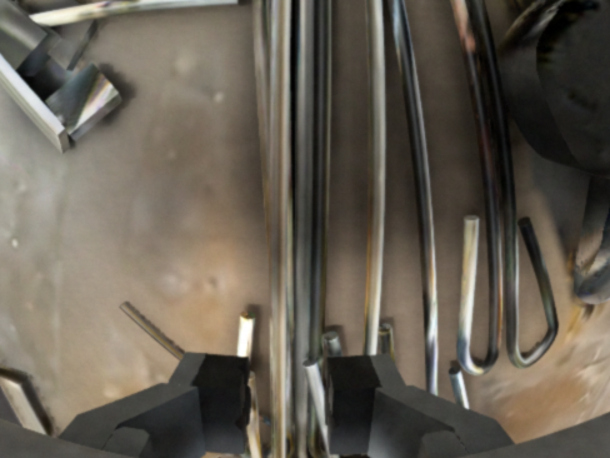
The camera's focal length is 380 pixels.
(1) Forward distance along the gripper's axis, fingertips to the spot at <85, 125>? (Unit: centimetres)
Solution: 3.4 cm
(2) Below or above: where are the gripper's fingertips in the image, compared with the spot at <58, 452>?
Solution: above
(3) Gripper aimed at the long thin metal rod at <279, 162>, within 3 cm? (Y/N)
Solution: N
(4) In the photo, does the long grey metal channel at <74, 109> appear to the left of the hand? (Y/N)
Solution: Y
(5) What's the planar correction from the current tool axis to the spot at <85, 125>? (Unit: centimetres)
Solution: 6.9 cm to the left, then 6.5 cm up
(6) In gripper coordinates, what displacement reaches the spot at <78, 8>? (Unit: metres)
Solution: 0.074 m to the left, then 0.107 m up, then 0.029 m forward
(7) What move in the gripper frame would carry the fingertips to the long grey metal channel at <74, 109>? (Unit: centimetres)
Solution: 7.3 cm to the left, then 7.1 cm up, then 3.2 cm forward
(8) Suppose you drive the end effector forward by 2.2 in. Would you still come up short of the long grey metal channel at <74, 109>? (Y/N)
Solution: N
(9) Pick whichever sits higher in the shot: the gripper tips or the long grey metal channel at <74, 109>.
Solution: the long grey metal channel at <74, 109>
